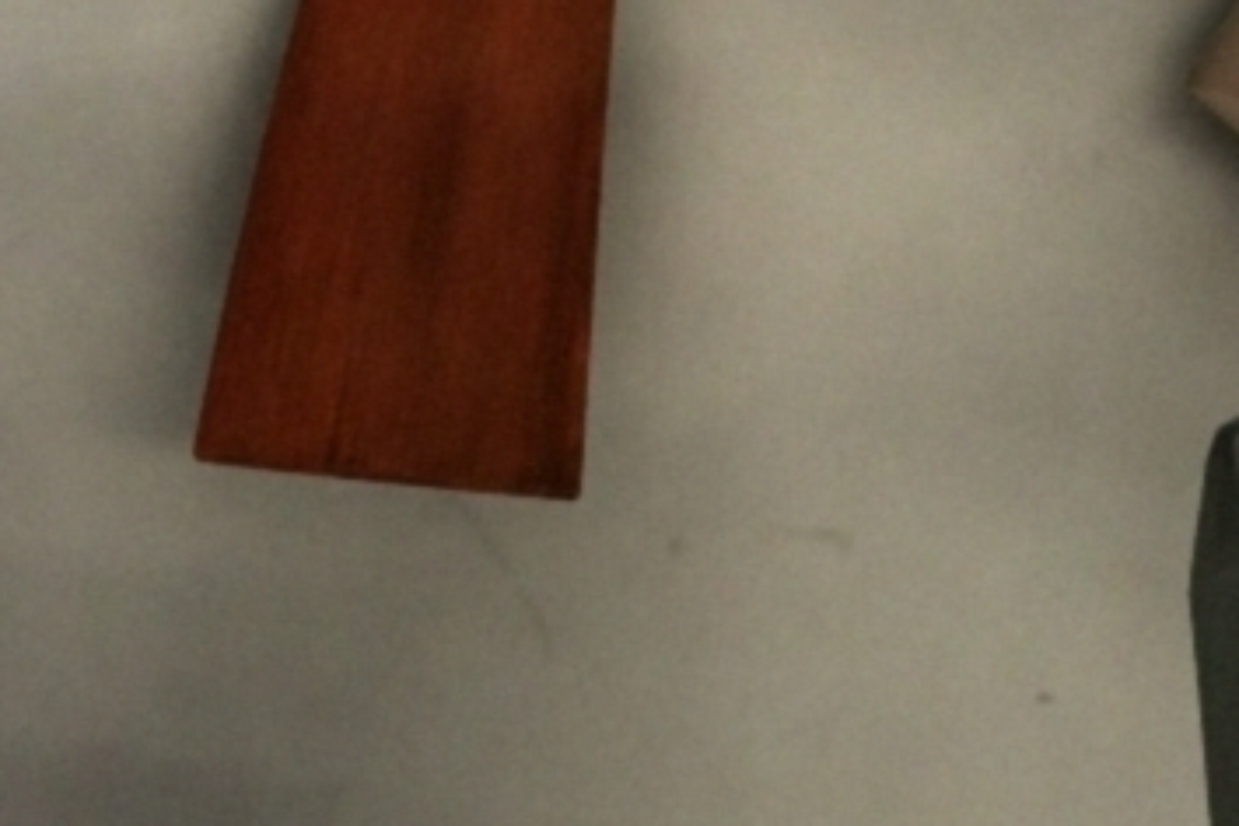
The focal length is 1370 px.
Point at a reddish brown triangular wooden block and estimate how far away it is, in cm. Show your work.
Location: (439, 316)
Opposite edges: (252, 183), (598, 217)
Apparent span = √((598 - 252)² + (217 - 183)²) = 348 px
True span ≈ 2.9 cm
Depth = focal length · true span / apparent span = 1370 · 2.9 / 348 = 11.4 cm
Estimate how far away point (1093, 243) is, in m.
0.147
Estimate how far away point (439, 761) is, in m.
0.150
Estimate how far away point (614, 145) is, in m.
0.139
